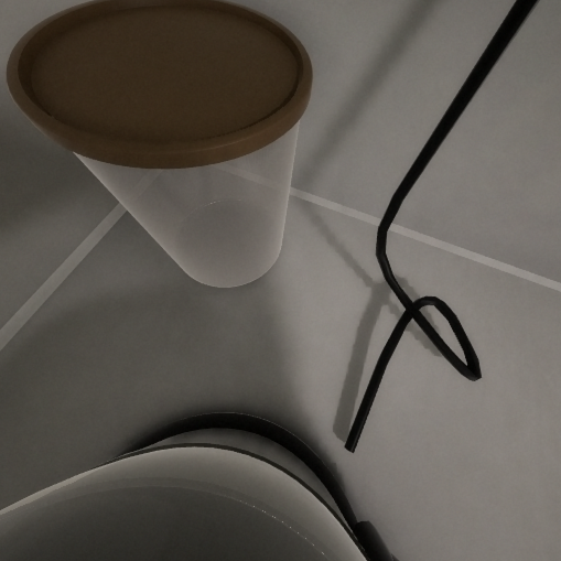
Given the round brown lid near 171,112 and pixel 446,160, return the one closer to the camera. round brown lid near 171,112
Seen from the camera, which is farther off, pixel 355,413 or pixel 422,114? pixel 355,413
How much distance separates the camera from pixel 107,301 in mm? Just the number. 202
Pixel 557,356 and pixel 467,118: which one is nearer to the camera? pixel 467,118
Less than 400 mm between the lens and pixel 23,422? yes
Between pixel 23,422 and the round brown lid near 171,112, what's the distance in mm? Just the number. 199
